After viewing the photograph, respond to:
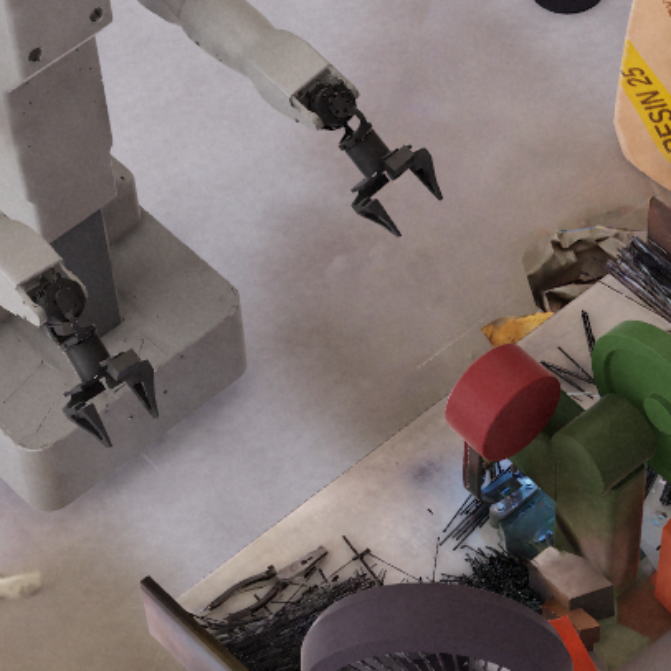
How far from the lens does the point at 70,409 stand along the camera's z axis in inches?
161.36

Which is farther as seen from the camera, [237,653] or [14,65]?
[14,65]

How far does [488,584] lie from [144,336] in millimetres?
1168

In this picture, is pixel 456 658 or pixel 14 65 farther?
pixel 14 65

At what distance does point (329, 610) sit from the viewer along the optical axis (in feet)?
11.598

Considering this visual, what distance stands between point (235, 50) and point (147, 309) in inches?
29.44

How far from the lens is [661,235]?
430.7cm

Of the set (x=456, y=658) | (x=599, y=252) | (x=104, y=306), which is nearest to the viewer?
(x=456, y=658)

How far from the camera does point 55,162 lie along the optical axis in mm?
4523

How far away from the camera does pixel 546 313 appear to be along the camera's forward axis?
4348 mm

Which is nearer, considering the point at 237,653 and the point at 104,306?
the point at 237,653

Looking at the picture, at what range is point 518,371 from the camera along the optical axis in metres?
3.682

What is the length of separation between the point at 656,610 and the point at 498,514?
27.1 cm

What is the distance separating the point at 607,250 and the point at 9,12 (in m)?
1.067

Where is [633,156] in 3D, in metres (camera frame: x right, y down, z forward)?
(0.578, -0.347, 5.405)

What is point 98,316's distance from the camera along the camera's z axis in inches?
193.08

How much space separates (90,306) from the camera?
486.8 cm

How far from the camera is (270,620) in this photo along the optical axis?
3.975 m

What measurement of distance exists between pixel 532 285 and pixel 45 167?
31.95 inches

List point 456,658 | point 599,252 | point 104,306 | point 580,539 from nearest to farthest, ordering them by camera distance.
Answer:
point 456,658 < point 580,539 < point 599,252 < point 104,306

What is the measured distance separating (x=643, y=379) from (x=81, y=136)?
4.068 ft

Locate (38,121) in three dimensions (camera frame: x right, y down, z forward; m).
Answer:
(-0.471, -0.339, 4.428)

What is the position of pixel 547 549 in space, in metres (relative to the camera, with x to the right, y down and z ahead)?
(0.298, 0.300, 3.918)
